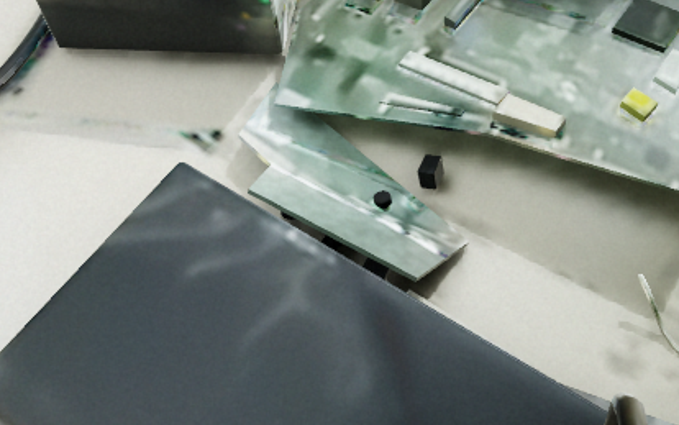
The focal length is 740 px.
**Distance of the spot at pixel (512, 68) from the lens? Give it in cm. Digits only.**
26.5

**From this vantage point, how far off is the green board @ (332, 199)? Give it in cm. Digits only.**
24.5

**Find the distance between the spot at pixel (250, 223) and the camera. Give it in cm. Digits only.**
21.4

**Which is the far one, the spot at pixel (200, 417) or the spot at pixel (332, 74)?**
spot at pixel (332, 74)

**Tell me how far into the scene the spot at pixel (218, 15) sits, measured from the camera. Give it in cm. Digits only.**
27.5

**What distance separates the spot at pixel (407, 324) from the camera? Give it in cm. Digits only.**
19.8

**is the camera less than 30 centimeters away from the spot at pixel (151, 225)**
yes

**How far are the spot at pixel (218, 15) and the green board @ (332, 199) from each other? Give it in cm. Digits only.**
8.6

